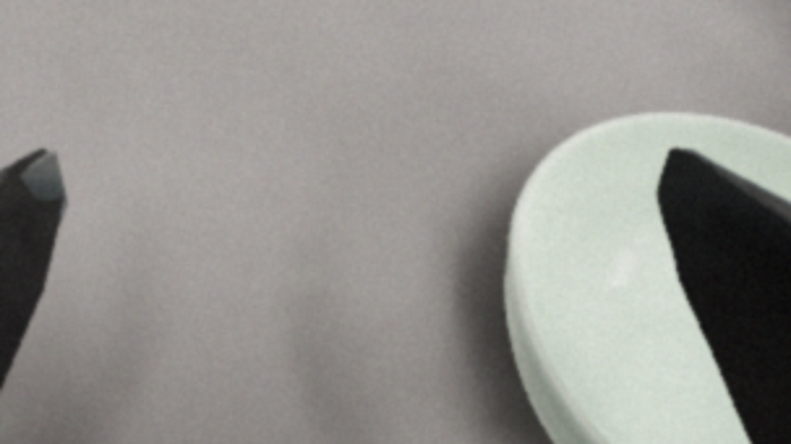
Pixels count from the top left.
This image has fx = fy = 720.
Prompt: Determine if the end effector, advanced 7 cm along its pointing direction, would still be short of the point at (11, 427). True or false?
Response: False

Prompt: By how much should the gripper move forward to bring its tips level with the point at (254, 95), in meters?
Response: About 0.168 m.

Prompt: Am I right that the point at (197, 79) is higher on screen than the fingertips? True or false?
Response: True.

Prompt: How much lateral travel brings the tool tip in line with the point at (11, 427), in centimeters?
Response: Roughly 9.4 cm to the left for the point at (11, 427).

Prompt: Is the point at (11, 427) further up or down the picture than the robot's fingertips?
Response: In the picture, the point at (11, 427) appears further down.

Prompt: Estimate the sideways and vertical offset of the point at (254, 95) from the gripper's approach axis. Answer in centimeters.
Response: To center the point at (254, 95) on the tool axis, the gripper moves 4.2 cm to the left and 7.8 cm down.

